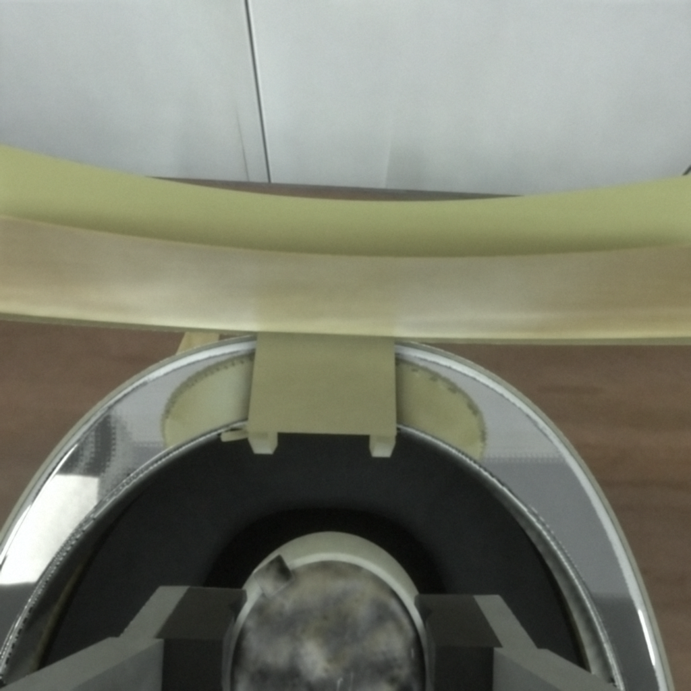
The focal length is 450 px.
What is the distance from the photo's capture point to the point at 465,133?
40.7 cm

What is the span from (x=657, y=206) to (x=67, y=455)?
0.097 meters

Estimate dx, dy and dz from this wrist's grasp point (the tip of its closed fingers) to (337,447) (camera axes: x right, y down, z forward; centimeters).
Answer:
(0.0, -1.8, 6.5)

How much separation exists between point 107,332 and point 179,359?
22.1cm

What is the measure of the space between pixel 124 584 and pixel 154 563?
0.018 meters

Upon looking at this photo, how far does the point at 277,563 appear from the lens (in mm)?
71

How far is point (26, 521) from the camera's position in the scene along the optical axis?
8.0cm

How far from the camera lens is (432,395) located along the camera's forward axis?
9.0cm

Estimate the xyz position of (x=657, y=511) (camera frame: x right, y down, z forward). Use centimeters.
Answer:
(16.5, 8.8, 23.8)

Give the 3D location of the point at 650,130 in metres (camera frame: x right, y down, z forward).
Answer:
(0.262, -0.185, 0.386)

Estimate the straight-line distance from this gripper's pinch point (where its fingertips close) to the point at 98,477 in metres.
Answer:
0.051

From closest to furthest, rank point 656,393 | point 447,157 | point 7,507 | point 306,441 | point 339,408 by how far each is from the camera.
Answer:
point 339,408 < point 306,441 < point 7,507 < point 656,393 < point 447,157

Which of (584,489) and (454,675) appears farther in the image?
(584,489)

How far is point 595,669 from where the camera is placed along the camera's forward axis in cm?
8.1

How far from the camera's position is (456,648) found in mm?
63

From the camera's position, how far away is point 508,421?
8.9cm

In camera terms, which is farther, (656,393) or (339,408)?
(656,393)

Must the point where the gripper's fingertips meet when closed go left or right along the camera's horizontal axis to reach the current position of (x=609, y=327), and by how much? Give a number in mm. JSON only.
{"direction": "right", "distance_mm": 30}

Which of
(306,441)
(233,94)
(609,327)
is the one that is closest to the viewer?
(609,327)

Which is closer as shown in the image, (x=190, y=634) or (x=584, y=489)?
(x=190, y=634)

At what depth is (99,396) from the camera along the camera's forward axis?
25.9 cm

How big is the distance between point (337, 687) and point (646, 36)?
1.443 ft

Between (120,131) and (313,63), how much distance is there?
0.655 ft

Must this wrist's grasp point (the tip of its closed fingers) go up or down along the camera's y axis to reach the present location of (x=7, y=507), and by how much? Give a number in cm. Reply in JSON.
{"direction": "down", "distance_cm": 3.1}

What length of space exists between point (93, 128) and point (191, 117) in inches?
3.83

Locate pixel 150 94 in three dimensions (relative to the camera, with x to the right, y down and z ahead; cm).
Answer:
(-17.2, -22.2, 39.7)

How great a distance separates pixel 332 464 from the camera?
0.162 m
